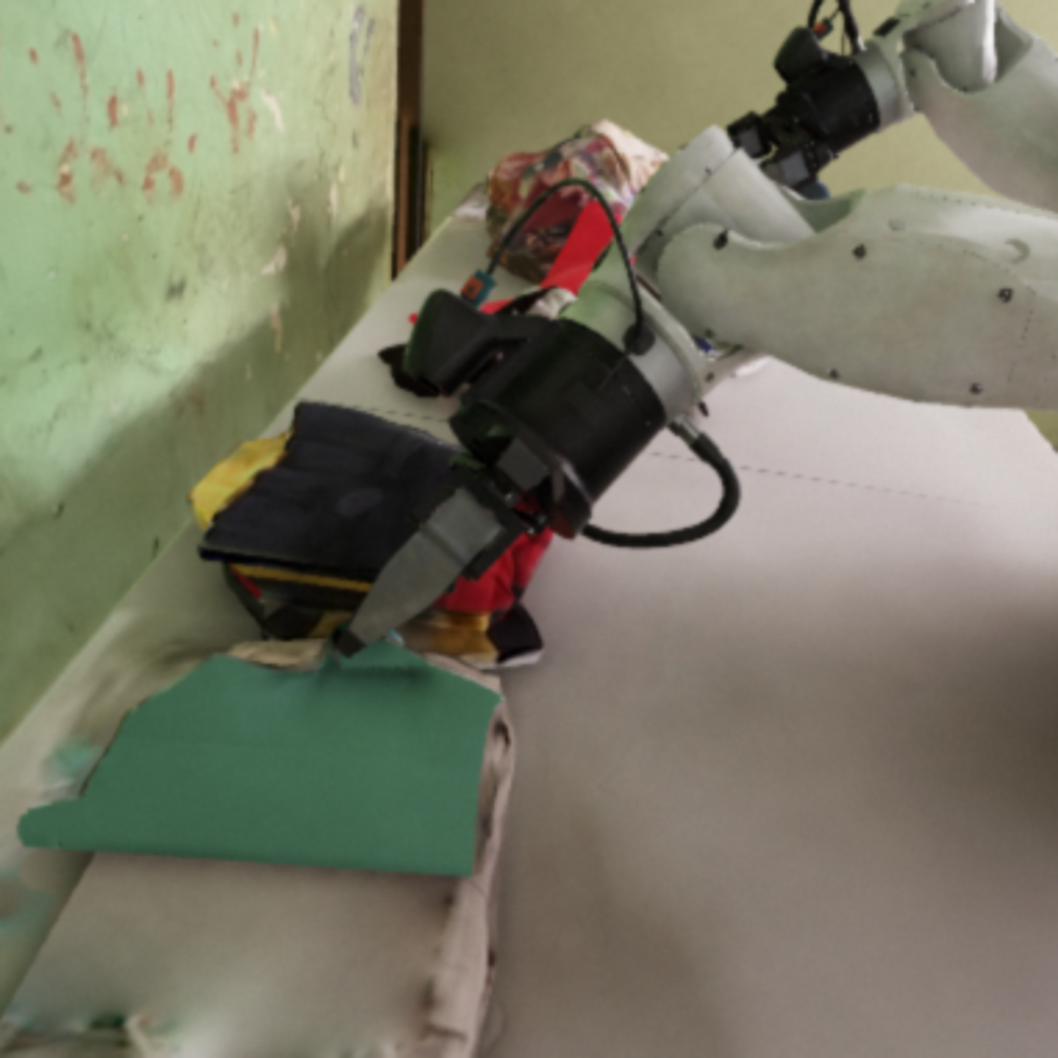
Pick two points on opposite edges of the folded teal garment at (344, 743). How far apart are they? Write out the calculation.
True size ≈ 15.2 cm
Edge pixels: (117, 728), (502, 755)
Apparent size = √((502 − 117)² + (755 − 728)²) = 386 px
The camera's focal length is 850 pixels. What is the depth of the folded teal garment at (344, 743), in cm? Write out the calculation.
Distance from the camera = focal length × true size ÷ apparent size = 850 × 15.2 ÷ 386 = 33.5 cm
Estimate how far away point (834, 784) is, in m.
0.454
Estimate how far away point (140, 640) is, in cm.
45.4
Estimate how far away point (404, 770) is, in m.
0.348
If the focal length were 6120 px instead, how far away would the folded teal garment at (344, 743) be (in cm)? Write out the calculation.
Distance from the camera = focal length × true size ÷ apparent size = 6120 × 15.2 ÷ 386 = 241.0 cm
